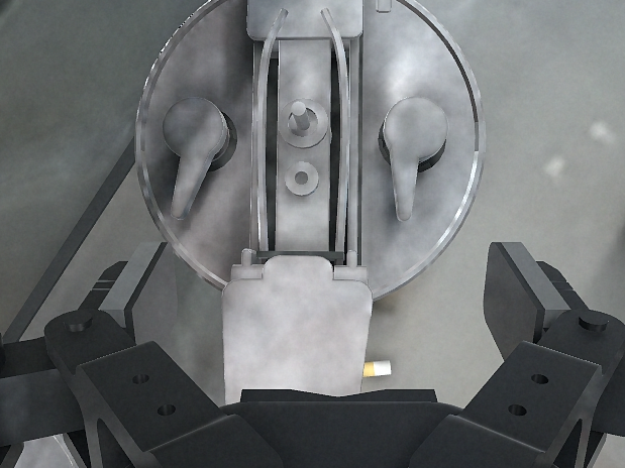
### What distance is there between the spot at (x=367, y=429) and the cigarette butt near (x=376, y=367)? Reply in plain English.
My estimate is 242 millimetres.

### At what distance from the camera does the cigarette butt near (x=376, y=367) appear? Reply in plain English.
It's roughly 333 millimetres from the lens.

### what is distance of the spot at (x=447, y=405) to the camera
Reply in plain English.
I'd estimate 101 millimetres.

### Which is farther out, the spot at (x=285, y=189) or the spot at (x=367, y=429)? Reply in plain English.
That would be the spot at (x=285, y=189).

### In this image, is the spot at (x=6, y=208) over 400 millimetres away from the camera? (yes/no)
no

